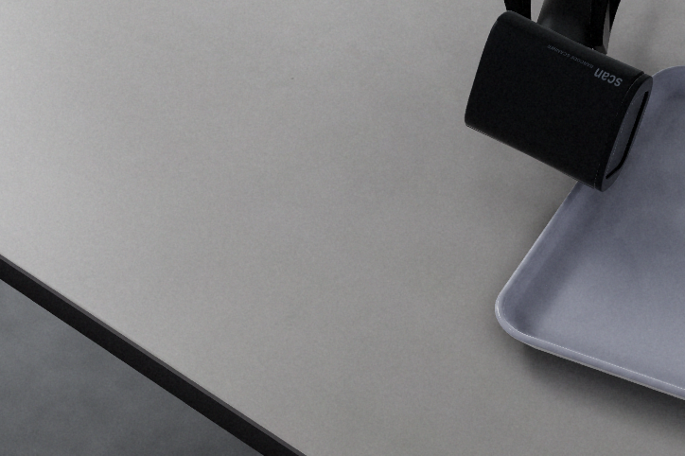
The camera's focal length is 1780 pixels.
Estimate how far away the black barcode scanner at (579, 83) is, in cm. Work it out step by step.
Actual size ≈ 9.7 cm
Endpoints: (487, 37), (644, 116)
Apparent size = √((644 - 487)² + (116 - 37)²) = 176 px
Depth = focal length × actual size / apparent size = 1780 × 9.7 / 176 = 98.1 cm
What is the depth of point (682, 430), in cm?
89.1
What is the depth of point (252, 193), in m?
1.069
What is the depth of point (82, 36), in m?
1.218
